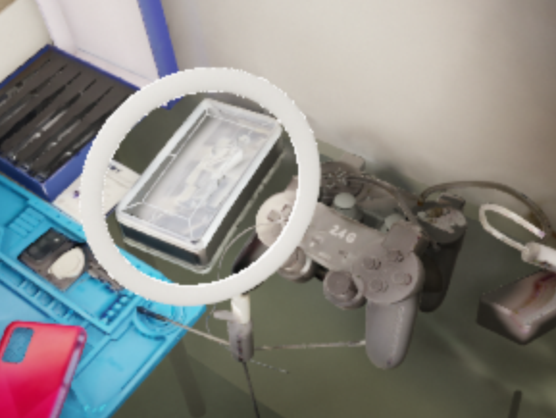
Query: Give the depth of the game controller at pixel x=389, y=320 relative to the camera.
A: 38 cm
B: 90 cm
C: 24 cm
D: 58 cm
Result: D: 58 cm
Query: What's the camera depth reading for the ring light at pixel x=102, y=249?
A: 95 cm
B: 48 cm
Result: B: 48 cm
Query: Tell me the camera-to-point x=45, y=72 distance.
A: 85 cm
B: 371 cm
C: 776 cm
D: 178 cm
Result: A: 85 cm
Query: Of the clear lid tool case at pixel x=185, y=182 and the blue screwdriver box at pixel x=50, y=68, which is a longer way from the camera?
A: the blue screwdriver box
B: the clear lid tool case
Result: A: the blue screwdriver box
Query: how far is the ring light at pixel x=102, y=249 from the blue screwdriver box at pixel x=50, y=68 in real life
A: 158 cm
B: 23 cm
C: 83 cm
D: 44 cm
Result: D: 44 cm
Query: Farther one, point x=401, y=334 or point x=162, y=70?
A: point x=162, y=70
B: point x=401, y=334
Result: A: point x=162, y=70
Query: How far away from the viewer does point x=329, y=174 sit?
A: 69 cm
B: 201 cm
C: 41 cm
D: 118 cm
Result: A: 69 cm
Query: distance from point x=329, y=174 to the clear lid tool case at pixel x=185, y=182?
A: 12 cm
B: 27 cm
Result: A: 12 cm
